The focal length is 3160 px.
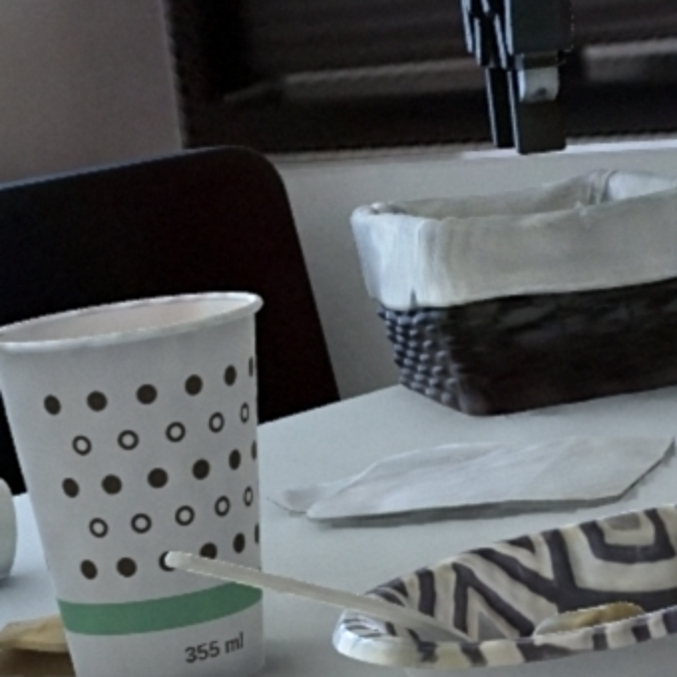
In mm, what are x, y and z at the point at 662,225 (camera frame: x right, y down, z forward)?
(145, -50, 1413)

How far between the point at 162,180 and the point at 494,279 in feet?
2.52

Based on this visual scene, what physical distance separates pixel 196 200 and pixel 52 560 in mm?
1185

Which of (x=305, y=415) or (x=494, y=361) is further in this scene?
(x=305, y=415)

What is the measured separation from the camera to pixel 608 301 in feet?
4.63

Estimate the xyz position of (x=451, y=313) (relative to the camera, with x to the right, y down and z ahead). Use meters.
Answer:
(0.050, -0.011, 1.407)

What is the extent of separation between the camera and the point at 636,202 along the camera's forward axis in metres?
1.41

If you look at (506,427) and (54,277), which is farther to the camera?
(54,277)

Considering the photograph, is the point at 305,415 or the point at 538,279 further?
the point at 305,415

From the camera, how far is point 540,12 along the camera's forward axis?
4.444 feet

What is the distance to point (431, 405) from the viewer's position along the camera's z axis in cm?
148.5

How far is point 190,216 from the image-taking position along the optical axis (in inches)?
84.45

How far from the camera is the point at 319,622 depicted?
41.13 inches

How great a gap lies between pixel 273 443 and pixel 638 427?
0.606 feet

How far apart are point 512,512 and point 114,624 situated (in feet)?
0.85

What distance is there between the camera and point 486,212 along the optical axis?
1576 mm

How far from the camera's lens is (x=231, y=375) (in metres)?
0.96

